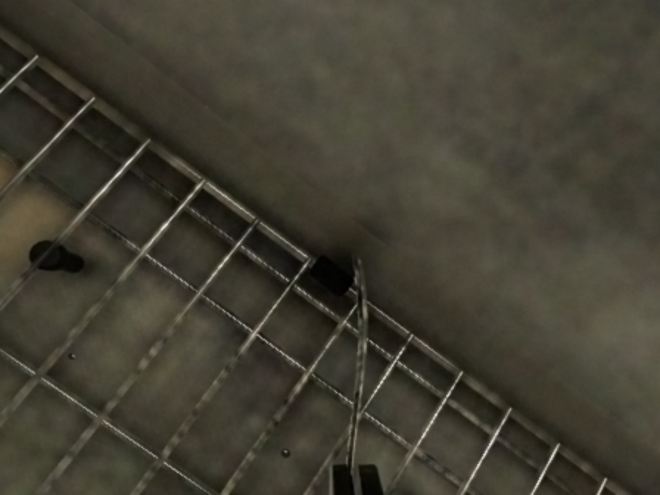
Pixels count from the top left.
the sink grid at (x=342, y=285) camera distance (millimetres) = 150
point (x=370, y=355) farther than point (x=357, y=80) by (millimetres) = 84
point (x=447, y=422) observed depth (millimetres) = 168
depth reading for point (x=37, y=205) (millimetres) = 158
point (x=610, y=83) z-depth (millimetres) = 55
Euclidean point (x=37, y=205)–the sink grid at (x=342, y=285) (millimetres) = 138
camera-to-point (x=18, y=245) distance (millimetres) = 154
